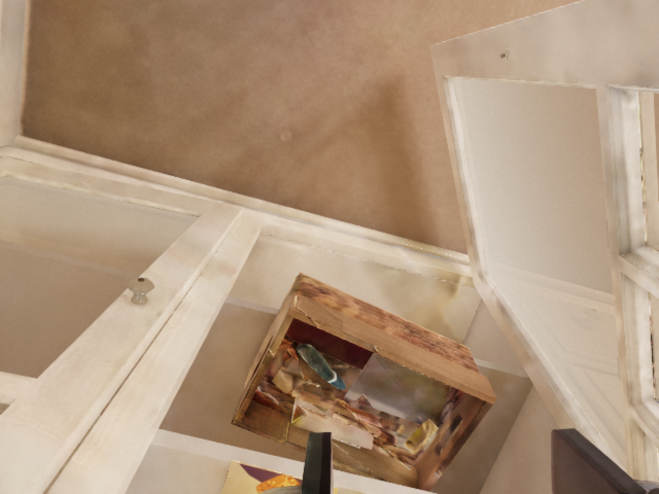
Q: How deep is the spot at pixel (19, 428) relative to the fingertips, in the gripper's pointing direction?
A: 201 millimetres
Q: From the wrist camera, does the spot at pixel (640, 349) show up left or right of the gripper?
A: Right
Q: Quick one: fingertip distance to the spot at pixel (623, 348)?
A: 287 millimetres
Q: would 510 millimetres of forward travel leave the gripper short of the spot at pixel (640, 349)
True or false?
A: False
Q: I need to line up with the spot at pixel (19, 428). How far sideways?
A: Left: 269 millimetres
